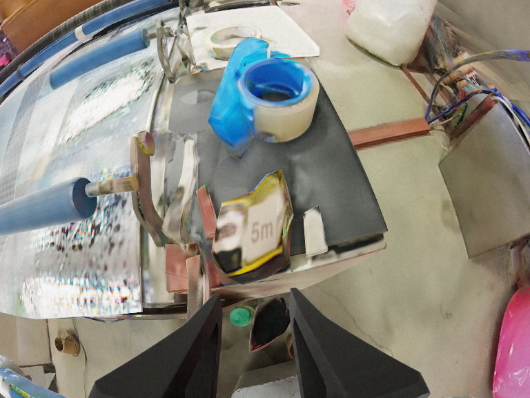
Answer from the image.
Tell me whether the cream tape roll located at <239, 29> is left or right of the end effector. left
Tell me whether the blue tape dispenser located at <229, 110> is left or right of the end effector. left
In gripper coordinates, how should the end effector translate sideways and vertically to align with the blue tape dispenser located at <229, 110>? 2.5 cm left, 9.1 cm up
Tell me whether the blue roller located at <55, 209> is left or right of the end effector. left
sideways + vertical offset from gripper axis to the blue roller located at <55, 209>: 16.0 cm left, 3.1 cm up
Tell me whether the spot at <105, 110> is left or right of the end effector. left
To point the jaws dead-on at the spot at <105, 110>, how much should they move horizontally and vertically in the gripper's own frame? 24.7 cm left, 11.7 cm up
